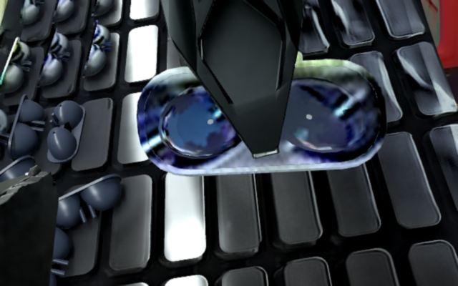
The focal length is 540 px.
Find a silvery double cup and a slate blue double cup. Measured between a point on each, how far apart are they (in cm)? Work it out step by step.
Silvery double cup: pixel (96, 46), depth ≈ 38.9 cm
Slate blue double cup: pixel (85, 196), depth ≈ 30.7 cm
Difference across the image ≈ 10.2 cm
Depth difference = 38.9 − 30.7 = 8.2 cm
Distance = √(difference across the image² + depth difference²) = √(10.2² + 8.2²) = 13.1 cm
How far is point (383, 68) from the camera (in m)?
0.350
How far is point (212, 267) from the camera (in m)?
0.289
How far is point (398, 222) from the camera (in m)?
0.281
